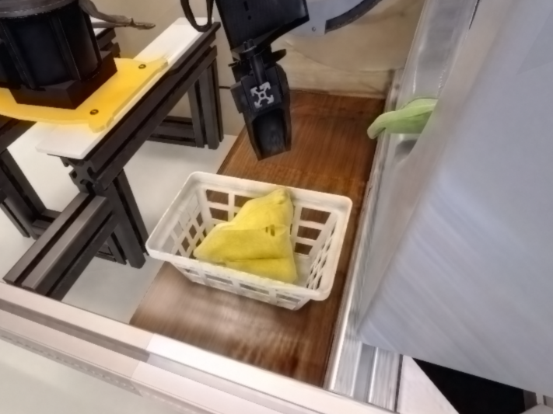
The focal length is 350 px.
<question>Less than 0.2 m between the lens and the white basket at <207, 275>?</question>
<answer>No</answer>
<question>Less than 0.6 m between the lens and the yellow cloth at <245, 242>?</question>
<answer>Yes</answer>
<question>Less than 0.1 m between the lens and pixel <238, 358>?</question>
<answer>No</answer>
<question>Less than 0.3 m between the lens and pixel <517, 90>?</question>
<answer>Yes</answer>
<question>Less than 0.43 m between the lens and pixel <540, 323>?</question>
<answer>Yes</answer>
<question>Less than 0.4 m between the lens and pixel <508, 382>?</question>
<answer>Yes</answer>
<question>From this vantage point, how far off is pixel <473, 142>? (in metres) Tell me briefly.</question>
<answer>I'd say 0.133 m.</answer>
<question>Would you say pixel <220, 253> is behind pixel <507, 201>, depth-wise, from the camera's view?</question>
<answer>Yes</answer>
